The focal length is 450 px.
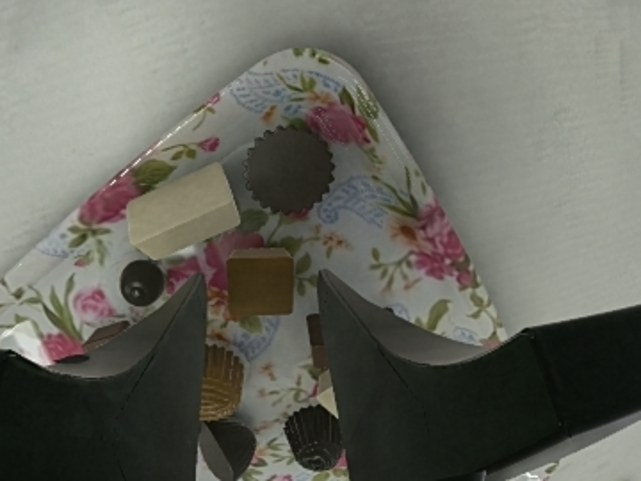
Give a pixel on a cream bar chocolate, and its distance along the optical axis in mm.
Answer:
(198, 216), 130 mm

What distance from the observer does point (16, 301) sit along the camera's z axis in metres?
0.15

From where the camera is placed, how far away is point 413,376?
0.06m

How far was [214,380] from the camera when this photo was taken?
0.16m

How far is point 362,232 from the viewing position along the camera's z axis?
164mm

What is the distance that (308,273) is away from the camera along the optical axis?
0.549ft

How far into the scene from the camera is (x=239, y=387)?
6.46 inches

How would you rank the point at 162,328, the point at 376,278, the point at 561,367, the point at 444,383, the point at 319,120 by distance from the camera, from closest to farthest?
the point at 561,367, the point at 444,383, the point at 162,328, the point at 319,120, the point at 376,278

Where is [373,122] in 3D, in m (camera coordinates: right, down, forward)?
(0.017, -0.038, 0.140)

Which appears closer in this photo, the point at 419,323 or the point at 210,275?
the point at 210,275

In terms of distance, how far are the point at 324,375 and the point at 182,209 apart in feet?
0.30

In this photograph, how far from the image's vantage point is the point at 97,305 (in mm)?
159

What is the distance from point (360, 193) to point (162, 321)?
88 millimetres

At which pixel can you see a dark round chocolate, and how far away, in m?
[300, 182], 0.140 m

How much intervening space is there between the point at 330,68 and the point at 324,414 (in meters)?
0.14

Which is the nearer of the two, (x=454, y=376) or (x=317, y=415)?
(x=454, y=376)

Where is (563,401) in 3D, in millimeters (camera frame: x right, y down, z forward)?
(20, 13, 31)

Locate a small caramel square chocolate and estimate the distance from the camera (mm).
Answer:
(266, 268), 146 mm

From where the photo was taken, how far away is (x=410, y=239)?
0.547 ft

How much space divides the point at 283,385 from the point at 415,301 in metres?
0.07

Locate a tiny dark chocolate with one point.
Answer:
(143, 275)
